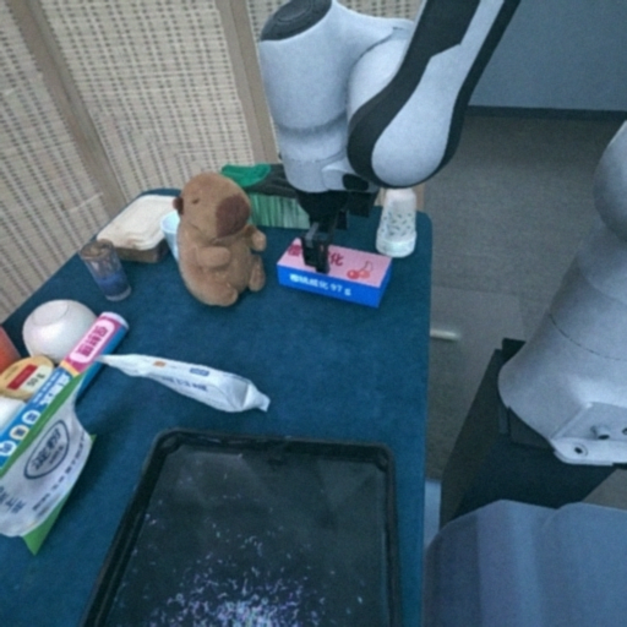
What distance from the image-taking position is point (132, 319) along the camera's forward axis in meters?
0.67

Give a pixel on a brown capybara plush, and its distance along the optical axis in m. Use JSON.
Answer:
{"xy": [210, 206], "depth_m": 0.563}

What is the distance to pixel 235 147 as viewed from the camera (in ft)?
3.56

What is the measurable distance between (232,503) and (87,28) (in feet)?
3.43

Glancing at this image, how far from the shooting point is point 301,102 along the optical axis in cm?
39.1

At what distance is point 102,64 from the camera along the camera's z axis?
37.15 inches

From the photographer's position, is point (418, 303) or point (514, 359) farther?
point (418, 303)

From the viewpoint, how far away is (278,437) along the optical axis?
46.3 cm

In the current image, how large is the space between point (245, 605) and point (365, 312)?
0.42m

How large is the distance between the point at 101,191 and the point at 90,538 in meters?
0.99

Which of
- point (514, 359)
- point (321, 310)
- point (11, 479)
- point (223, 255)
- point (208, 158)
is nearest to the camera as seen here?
point (11, 479)

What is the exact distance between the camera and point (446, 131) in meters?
0.34

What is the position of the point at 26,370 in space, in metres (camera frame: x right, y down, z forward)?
(-0.408, 0.081, 0.570)

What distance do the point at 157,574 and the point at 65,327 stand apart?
374 millimetres

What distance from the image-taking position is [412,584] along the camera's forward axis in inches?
15.25

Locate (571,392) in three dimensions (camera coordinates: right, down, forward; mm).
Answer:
(278, 85, 432)

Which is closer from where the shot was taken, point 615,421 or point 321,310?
point 615,421

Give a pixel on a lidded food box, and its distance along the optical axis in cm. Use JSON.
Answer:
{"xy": [151, 256], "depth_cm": 75.4}

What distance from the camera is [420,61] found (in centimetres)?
29.8
